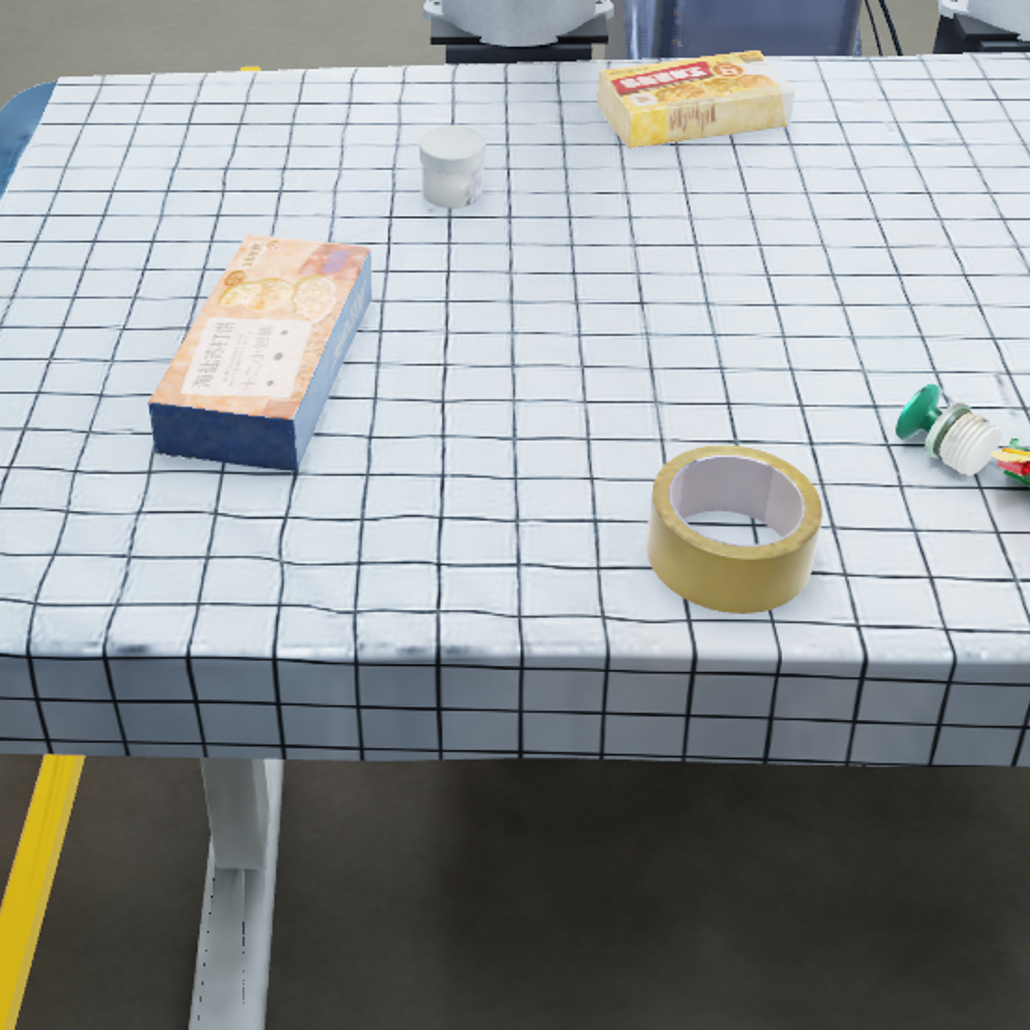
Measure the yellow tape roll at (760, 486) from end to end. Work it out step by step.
Actual size ≈ 9.5 cm
Opposite edges: (649, 512), (817, 546)
Size in the image = √((817 - 649)² + (546 - 512)²) = 171 px
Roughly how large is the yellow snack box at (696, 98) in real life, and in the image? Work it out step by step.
Actual size ≈ 16.2 cm
Opposite edges: (601, 111), (792, 86)
Size in the image = √((792 - 601)² + (111 - 86)²) = 193 px
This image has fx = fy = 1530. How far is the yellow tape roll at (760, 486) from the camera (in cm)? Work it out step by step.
Distance = focal length × actual size / size in the image = 1530 × 9.5 / 171 = 85.0 cm
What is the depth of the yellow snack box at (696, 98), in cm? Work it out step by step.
Distance = focal length × actual size / size in the image = 1530 × 16.2 / 193 = 128.4 cm
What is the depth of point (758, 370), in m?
1.06
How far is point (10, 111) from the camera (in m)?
1.42
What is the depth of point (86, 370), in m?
1.10
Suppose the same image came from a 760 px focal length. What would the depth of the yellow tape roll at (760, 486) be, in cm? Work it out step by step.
Distance = focal length × actual size / size in the image = 760 × 9.5 / 171 = 42.2 cm
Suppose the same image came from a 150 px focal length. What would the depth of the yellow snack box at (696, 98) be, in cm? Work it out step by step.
Distance = focal length × actual size / size in the image = 150 × 16.2 / 193 = 12.6 cm
